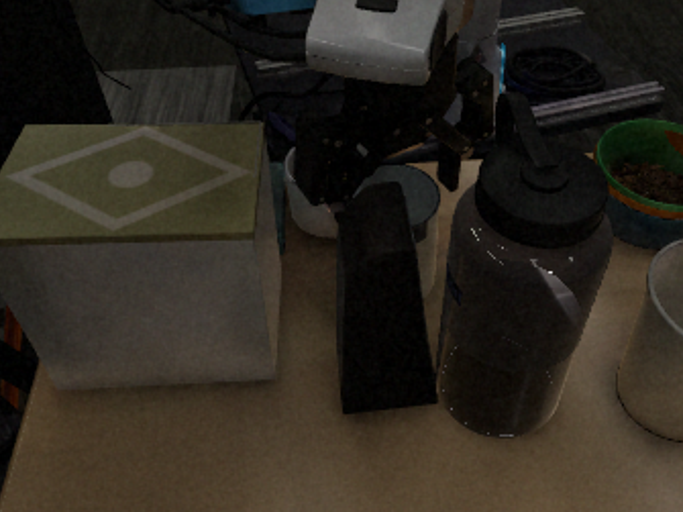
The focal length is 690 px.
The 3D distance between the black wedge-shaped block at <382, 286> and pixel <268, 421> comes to 16.0 cm.
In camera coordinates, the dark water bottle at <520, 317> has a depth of 37.1 cm.
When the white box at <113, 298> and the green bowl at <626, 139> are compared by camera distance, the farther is the green bowl.
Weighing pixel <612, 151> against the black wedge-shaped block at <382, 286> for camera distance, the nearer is the black wedge-shaped block at <382, 286>.
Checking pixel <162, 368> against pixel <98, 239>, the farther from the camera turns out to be pixel <162, 368>.
